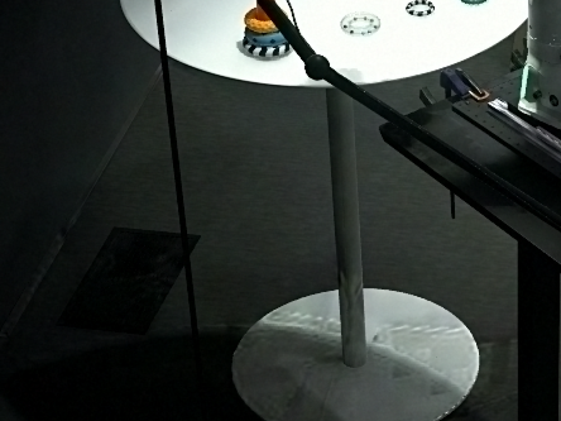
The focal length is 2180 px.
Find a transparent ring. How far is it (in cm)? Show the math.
Location: (349, 29)
Endpoints: (340, 24), (381, 24)
Apparent span = 381 − 340 = 41 px
Actual span ≈ 8.4 cm
Depth = focal length × actual span / apparent span = 2180 × 8.4 / 41 = 446.6 cm
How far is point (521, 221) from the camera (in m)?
3.888
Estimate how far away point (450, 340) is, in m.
5.346
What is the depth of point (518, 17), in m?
4.530
